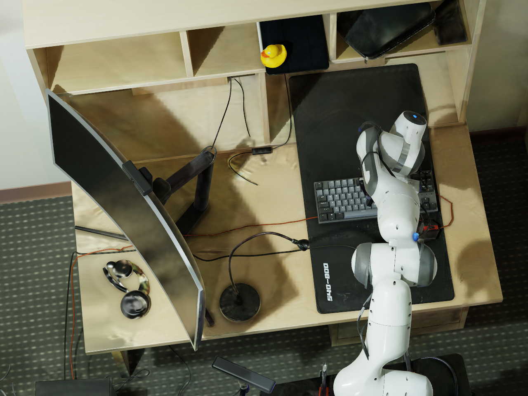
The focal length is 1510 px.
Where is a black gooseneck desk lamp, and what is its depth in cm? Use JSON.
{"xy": [241, 295], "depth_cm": 439.1}
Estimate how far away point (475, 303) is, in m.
4.388
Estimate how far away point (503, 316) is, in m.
5.157
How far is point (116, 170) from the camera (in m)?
4.047
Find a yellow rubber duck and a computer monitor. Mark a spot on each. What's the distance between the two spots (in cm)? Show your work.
Yellow rubber duck: at (269, 57), depth ~ 410.7 cm
Computer monitor: at (67, 133), depth ~ 418.7 cm
Difference across the image ~ 59.7 cm
Depth difference = 418.7 - 410.7 = 8.0 cm
Total distance = sqrt(difference across the image**2 + depth difference**2) = sqrt(59.7**2 + 8.0**2) = 60.2 cm
